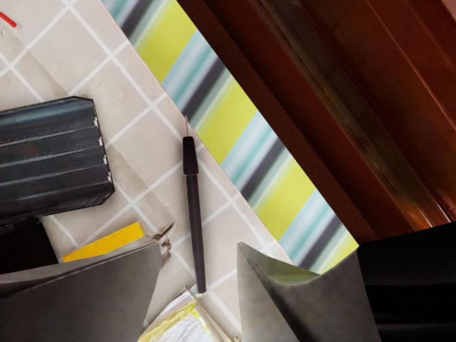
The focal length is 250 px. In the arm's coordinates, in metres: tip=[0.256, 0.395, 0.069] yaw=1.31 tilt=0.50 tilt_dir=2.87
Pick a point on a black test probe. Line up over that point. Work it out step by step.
Black test probe: at (192, 195)
Going straight down, the gripper lands at: (207, 219)
Error right in the picture ≈ -0.009 m
Error up in the picture ≈ 0.017 m
Picture right, in the arm's axes = (cos(yaw), sin(yaw)) = (cos(1.31), sin(1.31)) = (0.258, 0.966)
Picture up, in the arm's axes = (-sin(yaw), cos(yaw)) = (-0.966, 0.258)
Move = error right × picture right + error up × picture up = -0.009 × (0.258, 0.966) + 0.017 × (-0.966, 0.258) = (-0.019, -0.004) m
Goal = tip + move = (0.256, 0.395) + (-0.019, -0.004) = (0.237, 0.391) m
Length of the move = √((-0.019)² + (-0.004)²) = 0.019 m
Lined up before moving (within 0.02 m)? 0.019 < 0.02, so yes
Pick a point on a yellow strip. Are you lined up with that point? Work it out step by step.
Yellow strip: at (100, 246)
Going straight down, the gripper lands at: (207, 219)
Error right in the picture ≈ -0.069 m
Error up in the picture ≈ -0.016 m
Picture right, in the arm's axes = (cos(yaw), sin(yaw)) = (cos(1.31), sin(1.31)) = (0.258, 0.966)
Picture up, in the arm's axes = (-sin(yaw), cos(yaw)) = (-0.966, 0.258)
Move = error right × picture right + error up × picture up = -0.069 × (0.258, 0.966) + (-0.016) × (-0.966, 0.258) = (-0.002, -0.071) m
Goal = tip + move = (0.256, 0.395) + (-0.002, -0.071) = (0.254, 0.324) m
Length of the move = √((-0.002)² + (-0.071)²) = 0.071 m
Lined up (within 0.02 m)? 0.071 ≥ 0.02, so no
